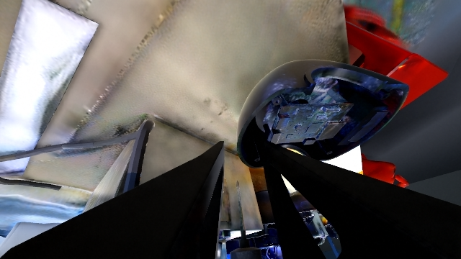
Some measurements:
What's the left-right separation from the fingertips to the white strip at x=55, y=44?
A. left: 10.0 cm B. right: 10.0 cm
A.
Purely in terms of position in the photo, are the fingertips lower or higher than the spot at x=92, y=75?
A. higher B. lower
B.
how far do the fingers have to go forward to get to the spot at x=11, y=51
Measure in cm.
0.9 cm
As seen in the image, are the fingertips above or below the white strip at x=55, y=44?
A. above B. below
B.
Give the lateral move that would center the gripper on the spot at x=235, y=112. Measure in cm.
left: 0.4 cm
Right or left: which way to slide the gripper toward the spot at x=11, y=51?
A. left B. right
A.
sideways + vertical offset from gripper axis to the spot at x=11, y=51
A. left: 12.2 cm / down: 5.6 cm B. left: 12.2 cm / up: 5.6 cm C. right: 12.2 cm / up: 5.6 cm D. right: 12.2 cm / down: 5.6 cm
B.
